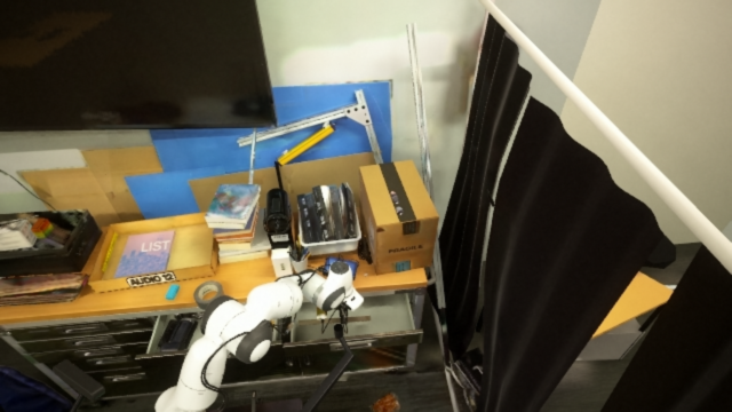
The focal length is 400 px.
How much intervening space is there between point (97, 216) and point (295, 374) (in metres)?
1.473

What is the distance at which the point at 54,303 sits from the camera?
1.681 m

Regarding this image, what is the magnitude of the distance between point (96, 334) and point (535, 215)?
184.5 cm

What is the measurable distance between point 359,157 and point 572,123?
1.223 m

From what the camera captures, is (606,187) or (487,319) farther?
(487,319)

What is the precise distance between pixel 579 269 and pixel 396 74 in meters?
1.337

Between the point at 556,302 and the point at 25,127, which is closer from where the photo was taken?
the point at 556,302

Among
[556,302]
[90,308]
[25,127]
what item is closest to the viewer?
[556,302]

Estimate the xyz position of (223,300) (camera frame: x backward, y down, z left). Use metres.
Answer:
(-1.132, 0.265, 0.400)

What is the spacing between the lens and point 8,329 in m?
1.673

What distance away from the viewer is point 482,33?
1.868 metres

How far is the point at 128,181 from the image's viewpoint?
7.064 feet

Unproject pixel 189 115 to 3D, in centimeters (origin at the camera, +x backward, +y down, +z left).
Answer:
(-180.5, -40.7, 79.2)

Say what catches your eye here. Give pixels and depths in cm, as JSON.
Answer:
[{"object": "drawer", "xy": [49, 358], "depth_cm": 183.4}, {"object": "closed drawers", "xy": [143, 322], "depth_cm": 173.7}, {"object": "wooden tray", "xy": [195, 235], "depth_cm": 195.8}, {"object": "brown cardboard box", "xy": [394, 196], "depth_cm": 167.7}]

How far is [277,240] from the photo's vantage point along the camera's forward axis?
1.832m

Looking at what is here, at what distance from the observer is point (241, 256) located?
1831mm

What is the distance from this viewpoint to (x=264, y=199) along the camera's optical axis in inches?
92.67

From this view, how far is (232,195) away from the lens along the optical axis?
1.812 m
